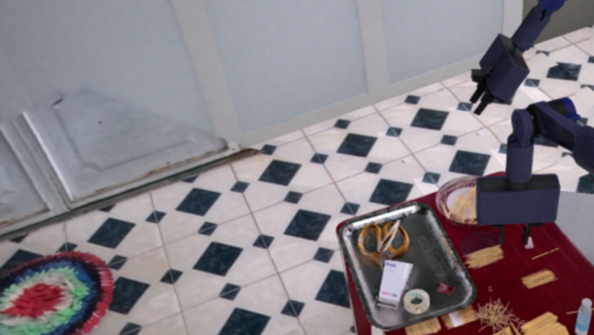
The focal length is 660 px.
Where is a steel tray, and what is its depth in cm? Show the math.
Location: (455, 272)
Edge pixels: (354, 283), (453, 246)
Span in the image = √((453 − 354)² + (283 − 246)²) = 106 px
Real span ≈ 21.5 cm
Depth = focal length × real span / span in the image = 660 × 21.5 / 106 = 133.9 cm
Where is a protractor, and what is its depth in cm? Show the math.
Location: (466, 245)
Edge pixels: (460, 247), (497, 234)
Span in the image = √((497 − 460)² + (247 − 234)²) = 39 px
Real span ≈ 8.5 cm
Depth = focal length × real span / span in the image = 660 × 8.5 / 39 = 143.8 cm
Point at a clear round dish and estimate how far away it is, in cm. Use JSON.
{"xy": [448, 203], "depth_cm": 145.3}
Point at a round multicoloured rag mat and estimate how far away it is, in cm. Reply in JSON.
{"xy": [31, 306], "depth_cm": 200.7}
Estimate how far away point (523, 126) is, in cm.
109.7
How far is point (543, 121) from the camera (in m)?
1.09
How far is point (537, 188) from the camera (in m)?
1.20
